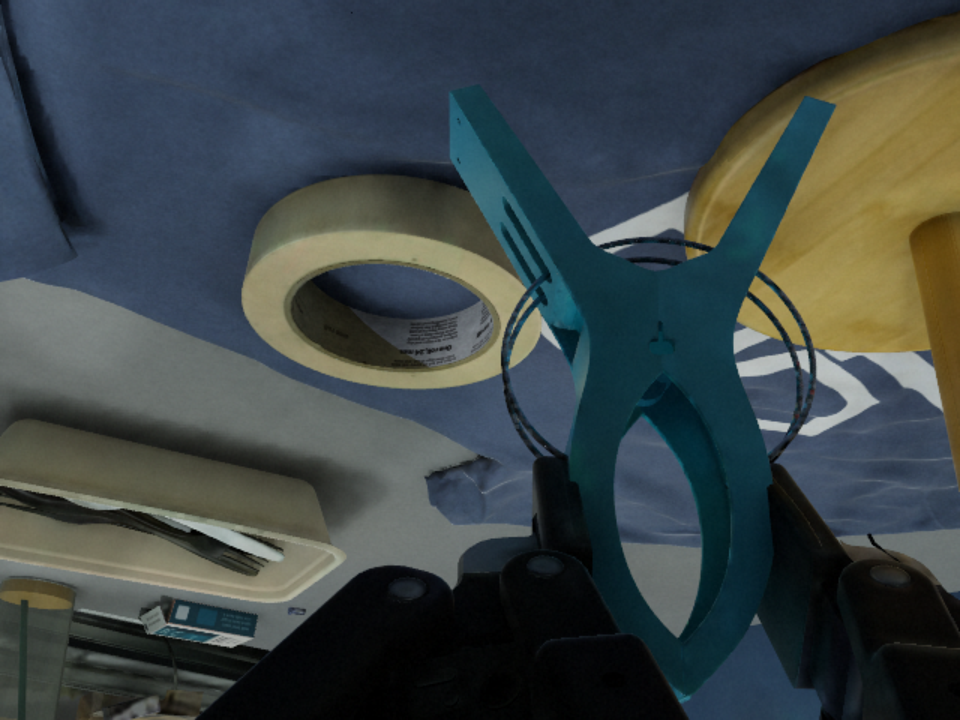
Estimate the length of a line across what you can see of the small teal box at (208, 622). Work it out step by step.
True span ≈ 11.7 cm
Opposite edges: (139, 612), (254, 630)
Span in pixels = √((254 - 139)² + (630 - 612)²) = 116 px
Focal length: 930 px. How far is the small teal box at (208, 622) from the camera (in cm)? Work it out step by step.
Depth = focal length × true span / span in pixels = 930 × 11.7 / 116 = 93.8 cm
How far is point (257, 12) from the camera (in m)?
0.258
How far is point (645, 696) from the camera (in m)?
0.091
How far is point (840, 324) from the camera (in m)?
0.355
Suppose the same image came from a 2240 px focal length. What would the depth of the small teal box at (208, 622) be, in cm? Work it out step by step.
Depth = focal length × true span / span in pixels = 2240 × 11.7 / 116 = 225.9 cm
